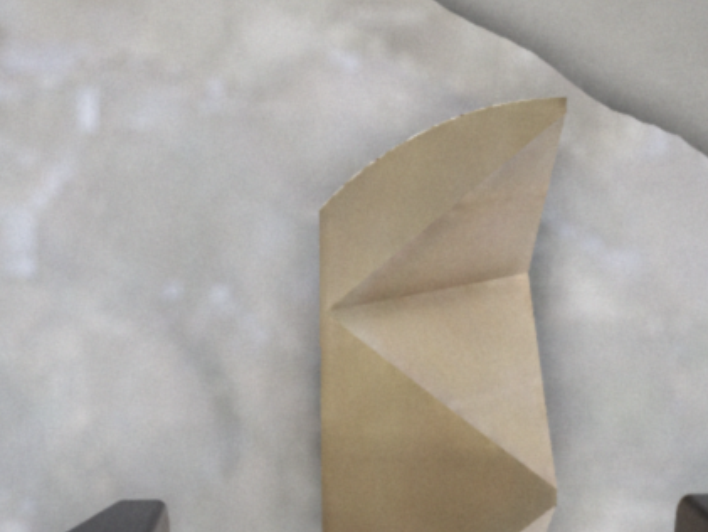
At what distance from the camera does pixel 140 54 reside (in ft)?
0.448

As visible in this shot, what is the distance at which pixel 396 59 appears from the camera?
5.39 inches

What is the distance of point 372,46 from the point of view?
136mm

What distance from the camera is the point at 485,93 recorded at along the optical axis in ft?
0.448

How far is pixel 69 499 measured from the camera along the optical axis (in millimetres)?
135

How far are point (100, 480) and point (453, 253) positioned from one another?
49mm

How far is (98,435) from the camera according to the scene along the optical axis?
13.7 centimetres

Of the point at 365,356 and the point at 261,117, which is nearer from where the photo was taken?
the point at 365,356

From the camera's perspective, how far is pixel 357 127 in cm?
14.0

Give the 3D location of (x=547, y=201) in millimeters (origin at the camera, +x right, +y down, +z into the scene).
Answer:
(22, -7, 140)

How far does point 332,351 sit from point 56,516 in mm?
42

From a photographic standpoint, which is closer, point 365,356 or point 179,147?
point 365,356

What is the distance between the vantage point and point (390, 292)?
11.7 centimetres

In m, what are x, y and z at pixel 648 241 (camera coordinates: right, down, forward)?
(0.033, -0.003, 0.139)

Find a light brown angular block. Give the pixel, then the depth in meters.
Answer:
(449,438), 0.114 meters

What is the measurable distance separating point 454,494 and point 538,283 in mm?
35
